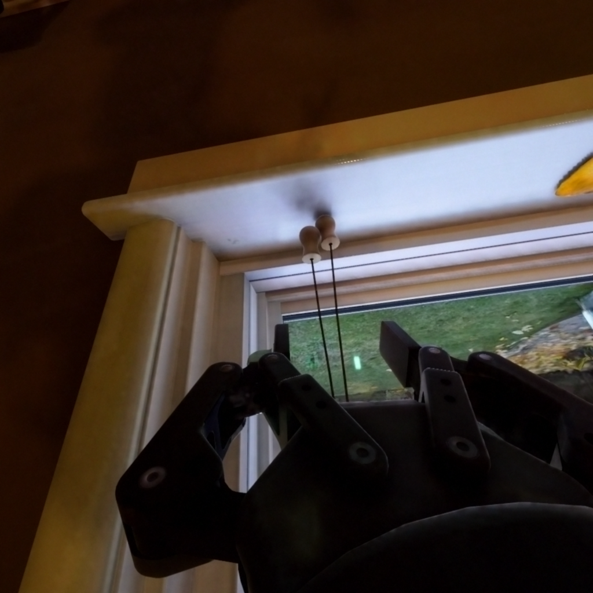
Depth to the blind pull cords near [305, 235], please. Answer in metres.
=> 0.239 m
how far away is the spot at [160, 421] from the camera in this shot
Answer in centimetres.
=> 18.7 cm
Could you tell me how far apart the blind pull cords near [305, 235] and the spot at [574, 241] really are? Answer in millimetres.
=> 278 mm
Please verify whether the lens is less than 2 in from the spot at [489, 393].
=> no
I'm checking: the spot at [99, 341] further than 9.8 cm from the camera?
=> yes
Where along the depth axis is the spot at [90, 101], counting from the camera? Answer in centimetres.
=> 42.0 cm
